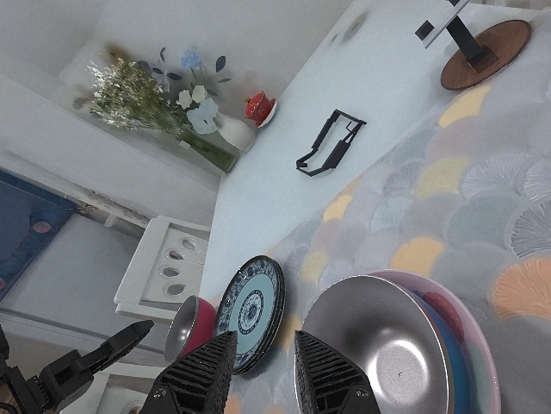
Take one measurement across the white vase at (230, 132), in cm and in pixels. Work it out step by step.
Physical size ≈ 8.5 cm
Edges: (226, 140), (238, 119)
Size in pixels = sqrt((238 - 226)^2 + (140 - 119)^2) = 24 px
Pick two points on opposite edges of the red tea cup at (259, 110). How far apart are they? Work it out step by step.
Physical size ≈ 8.6 cm
Edges: (254, 120), (267, 98)
Size in pixels = sqrt((267 - 254)^2 + (120 - 98)^2) = 26 px
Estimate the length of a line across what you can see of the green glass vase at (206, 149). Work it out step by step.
Physical size ≈ 22.5 cm
Edges: (178, 132), (234, 166)
Size in pixels = sqrt((234 - 178)^2 + (166 - 132)^2) = 66 px
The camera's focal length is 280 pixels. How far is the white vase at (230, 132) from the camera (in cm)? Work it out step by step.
Depth = focal length * physical size / size in pixels = 280 * 8.5 / 24 = 99.2 cm
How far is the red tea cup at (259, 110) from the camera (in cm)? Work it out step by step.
Depth = focal length * physical size / size in pixels = 280 * 8.6 / 26 = 92.6 cm
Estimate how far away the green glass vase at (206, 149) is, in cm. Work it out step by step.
Depth = focal length * physical size / size in pixels = 280 * 22.5 / 66 = 95.5 cm
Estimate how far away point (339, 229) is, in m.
0.39
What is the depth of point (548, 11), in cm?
29.0
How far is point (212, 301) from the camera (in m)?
0.63
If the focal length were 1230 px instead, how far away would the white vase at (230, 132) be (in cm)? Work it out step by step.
Depth = focal length * physical size / size in pixels = 1230 * 8.5 / 24 = 435.6 cm
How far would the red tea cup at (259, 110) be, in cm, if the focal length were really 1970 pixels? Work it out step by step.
Depth = focal length * physical size / size in pixels = 1970 * 8.6 / 26 = 651.6 cm
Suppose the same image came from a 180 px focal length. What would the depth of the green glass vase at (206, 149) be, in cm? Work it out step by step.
Depth = focal length * physical size / size in pixels = 180 * 22.5 / 66 = 61.4 cm
